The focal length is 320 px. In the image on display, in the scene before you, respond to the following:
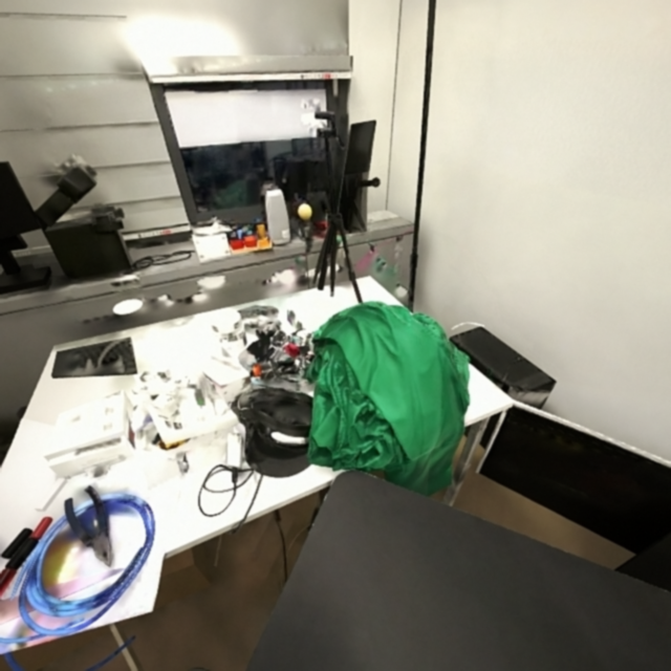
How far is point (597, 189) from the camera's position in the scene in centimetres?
107.3

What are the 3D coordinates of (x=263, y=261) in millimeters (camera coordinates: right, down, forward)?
(-359, -370, 1602)

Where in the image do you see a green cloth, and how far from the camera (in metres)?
(388, 369), 0.756 metres

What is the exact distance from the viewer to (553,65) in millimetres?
1083

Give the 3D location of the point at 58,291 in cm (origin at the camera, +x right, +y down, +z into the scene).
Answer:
(-111.1, -17.4, 128.3)

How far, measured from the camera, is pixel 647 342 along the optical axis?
107.0 cm

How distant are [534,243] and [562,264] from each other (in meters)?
0.143

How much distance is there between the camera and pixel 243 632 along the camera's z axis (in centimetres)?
102.5

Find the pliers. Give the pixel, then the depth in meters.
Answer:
(99,544), 0.609 meters

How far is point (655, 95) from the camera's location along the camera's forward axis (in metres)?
0.889

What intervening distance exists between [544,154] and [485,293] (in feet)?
2.058

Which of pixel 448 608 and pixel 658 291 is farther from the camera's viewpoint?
pixel 658 291

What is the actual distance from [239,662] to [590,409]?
1539mm

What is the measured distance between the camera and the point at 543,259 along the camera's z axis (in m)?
1.304

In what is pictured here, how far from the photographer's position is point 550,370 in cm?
141.8

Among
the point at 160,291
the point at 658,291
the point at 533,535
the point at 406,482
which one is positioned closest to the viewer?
the point at 406,482

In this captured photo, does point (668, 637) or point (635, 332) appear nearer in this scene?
point (668, 637)

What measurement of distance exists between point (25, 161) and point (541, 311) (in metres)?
2.219

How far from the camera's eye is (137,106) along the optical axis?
134.8 cm
